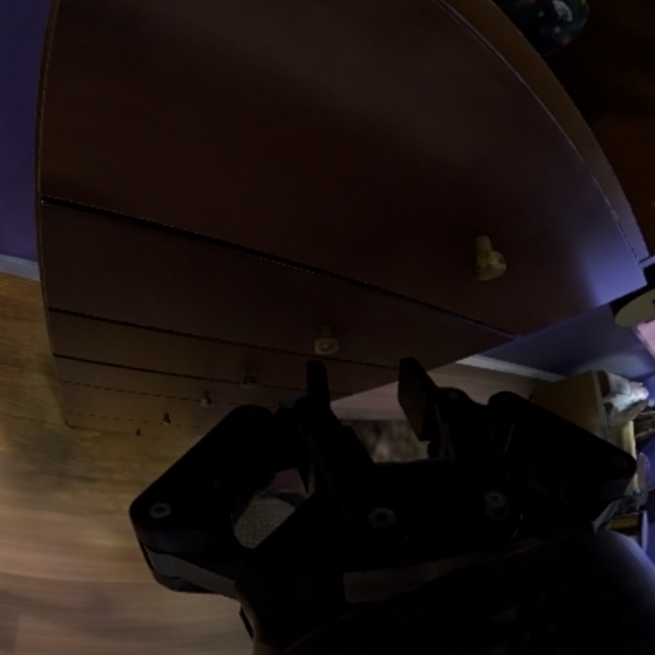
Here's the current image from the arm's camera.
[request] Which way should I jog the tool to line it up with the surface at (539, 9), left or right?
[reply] Right.
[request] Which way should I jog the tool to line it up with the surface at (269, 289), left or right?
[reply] Left.
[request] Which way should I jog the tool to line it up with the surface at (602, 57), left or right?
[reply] Right.
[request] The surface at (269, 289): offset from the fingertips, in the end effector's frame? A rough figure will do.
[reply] 0.04 m left / 0.03 m up / 0.04 m forward.
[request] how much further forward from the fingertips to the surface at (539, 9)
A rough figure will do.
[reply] 0.12 m.
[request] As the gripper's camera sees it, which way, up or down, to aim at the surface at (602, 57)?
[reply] Up.
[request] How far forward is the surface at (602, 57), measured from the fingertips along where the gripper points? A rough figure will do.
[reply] 0.12 m.
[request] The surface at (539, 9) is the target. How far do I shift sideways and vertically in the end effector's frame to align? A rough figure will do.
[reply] 0.19 m right / 0.28 m up.
